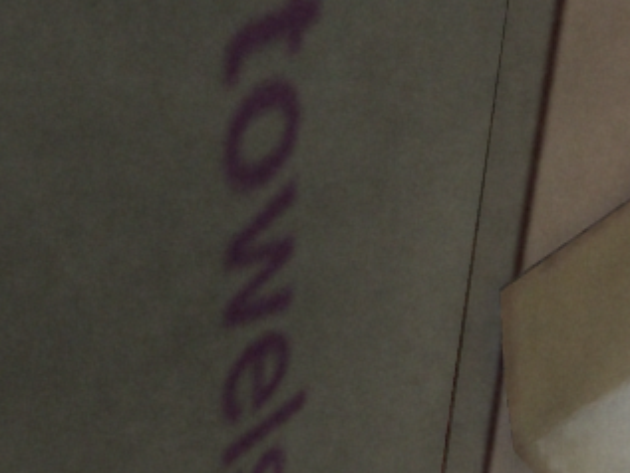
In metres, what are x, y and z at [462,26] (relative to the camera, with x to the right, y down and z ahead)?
(0.015, -0.021, 0.122)

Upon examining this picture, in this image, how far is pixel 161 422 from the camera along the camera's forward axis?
0.106m

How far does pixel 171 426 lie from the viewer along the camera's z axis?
108 millimetres

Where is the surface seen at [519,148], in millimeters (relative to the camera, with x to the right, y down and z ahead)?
(24, -10, 143)

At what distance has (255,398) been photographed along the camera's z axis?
0.118 m

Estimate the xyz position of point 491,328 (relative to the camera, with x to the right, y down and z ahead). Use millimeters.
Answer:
(23, 12, 159)

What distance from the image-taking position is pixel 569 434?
181 millimetres

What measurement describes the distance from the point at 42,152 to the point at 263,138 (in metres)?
0.025

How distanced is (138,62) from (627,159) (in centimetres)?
9.5

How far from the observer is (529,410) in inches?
6.76

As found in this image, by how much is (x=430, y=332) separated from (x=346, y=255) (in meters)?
0.029

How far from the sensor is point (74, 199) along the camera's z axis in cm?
8.5

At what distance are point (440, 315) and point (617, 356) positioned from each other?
49 mm

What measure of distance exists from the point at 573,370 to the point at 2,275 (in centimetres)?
11.2

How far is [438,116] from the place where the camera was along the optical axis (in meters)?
0.126

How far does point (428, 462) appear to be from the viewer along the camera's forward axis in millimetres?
162

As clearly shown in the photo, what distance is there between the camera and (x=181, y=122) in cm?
9.2

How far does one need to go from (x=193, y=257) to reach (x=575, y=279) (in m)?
0.080
